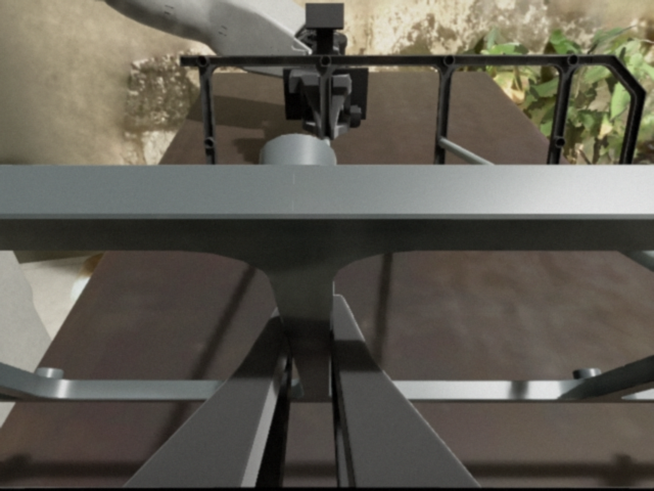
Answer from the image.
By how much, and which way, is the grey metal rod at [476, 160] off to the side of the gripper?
right: 12.6 centimetres
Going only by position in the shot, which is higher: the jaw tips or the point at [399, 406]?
the jaw tips
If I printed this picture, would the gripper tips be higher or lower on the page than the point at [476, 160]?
lower
